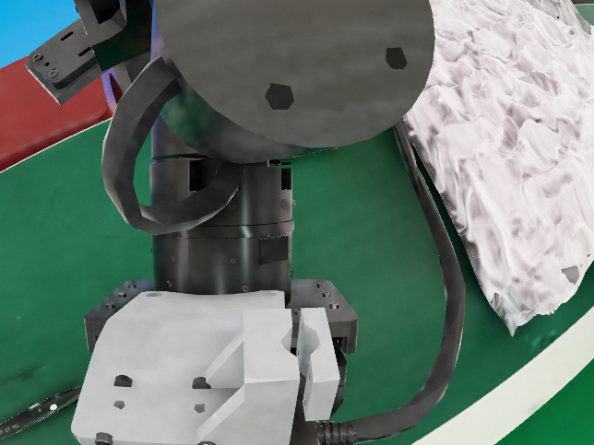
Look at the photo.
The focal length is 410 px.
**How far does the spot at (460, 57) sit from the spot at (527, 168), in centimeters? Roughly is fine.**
12 centimeters

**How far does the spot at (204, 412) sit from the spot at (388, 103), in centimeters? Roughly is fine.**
8 centimeters

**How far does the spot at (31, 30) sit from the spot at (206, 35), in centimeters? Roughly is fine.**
188 centimeters

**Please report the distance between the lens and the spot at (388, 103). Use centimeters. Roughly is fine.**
8 centimeters

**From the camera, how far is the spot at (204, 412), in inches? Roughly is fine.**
3 inches

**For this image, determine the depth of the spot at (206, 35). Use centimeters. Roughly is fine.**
6 centimeters

